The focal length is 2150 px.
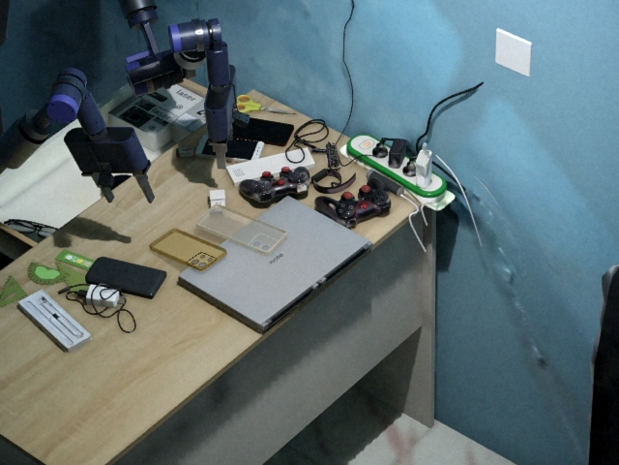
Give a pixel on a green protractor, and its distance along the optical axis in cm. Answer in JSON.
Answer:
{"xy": [39, 277], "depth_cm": 444.5}

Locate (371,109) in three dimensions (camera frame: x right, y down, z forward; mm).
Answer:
(136, -268, 4694)

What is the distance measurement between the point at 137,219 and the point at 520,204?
2.673 feet

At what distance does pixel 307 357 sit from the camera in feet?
14.962

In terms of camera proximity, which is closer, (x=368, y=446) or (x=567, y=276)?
(x=567, y=276)

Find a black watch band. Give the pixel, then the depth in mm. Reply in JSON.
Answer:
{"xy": [338, 189], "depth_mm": 4617}

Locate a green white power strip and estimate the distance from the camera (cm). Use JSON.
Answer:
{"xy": [435, 200], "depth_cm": 457.4}

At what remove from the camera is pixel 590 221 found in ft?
14.508

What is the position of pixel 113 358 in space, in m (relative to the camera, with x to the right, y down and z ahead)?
(-0.389, 0.251, 4.260)

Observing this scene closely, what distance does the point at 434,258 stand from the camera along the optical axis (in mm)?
4770

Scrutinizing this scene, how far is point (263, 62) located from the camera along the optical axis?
4.855m

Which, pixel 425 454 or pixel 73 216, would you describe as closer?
pixel 73 216

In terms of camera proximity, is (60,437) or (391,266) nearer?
(60,437)

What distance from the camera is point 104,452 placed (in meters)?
4.068

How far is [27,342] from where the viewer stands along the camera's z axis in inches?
169.42

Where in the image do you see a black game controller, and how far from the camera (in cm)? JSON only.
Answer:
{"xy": [299, 182], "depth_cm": 457.2}

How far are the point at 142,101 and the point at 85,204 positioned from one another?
33.2cm

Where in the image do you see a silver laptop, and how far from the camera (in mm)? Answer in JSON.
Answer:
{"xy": [248, 271], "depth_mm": 4405}

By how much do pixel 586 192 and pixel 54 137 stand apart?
1.231 meters

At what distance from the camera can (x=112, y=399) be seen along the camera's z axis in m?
4.174

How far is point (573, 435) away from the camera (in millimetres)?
4825

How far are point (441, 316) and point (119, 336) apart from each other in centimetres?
91.3

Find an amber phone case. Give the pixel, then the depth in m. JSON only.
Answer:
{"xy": [180, 242], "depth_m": 4.502}
